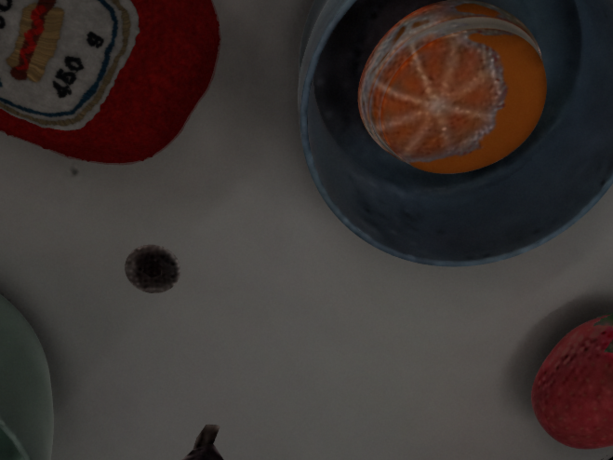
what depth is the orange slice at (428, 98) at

That's 362 mm.

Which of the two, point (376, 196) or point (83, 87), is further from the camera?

I'd go with point (376, 196).

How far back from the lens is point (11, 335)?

400 mm or so.

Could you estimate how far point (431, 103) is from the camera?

Maybe 363 mm.

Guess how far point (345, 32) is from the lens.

Maybe 396 mm.

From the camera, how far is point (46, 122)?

About 330 mm.

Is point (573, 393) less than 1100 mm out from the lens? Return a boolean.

true

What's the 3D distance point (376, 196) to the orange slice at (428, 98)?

Roughly 51 mm in a straight line.

